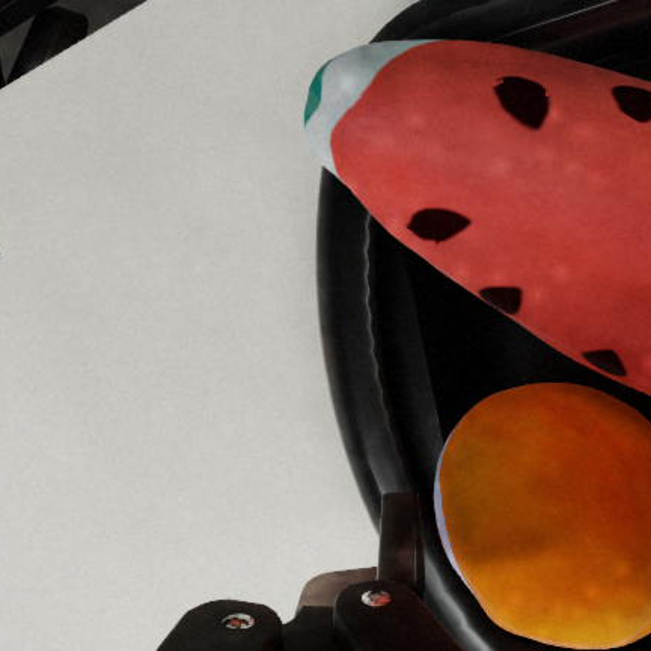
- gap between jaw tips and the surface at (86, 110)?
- The surface at (86, 110) is 7.2 in away.
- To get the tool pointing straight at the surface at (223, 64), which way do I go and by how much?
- 3.2 in left and 3.7 in up, then it's aligned.
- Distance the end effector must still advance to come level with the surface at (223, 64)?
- Roughly 3.0 in ahead of the tips.
